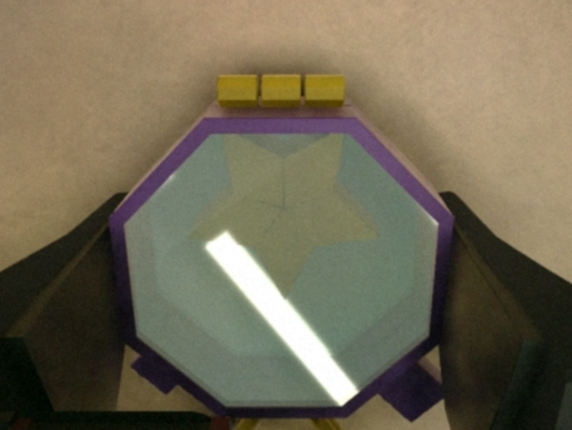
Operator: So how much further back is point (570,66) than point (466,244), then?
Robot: I'd say 23 millimetres.
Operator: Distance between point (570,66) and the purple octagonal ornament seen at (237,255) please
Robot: Roughly 97 millimetres.
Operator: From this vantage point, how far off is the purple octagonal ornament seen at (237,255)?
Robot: I'd say 144 millimetres.
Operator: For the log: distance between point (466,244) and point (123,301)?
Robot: I get 81 millimetres.
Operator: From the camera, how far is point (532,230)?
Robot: I'd estimate 173 millimetres.
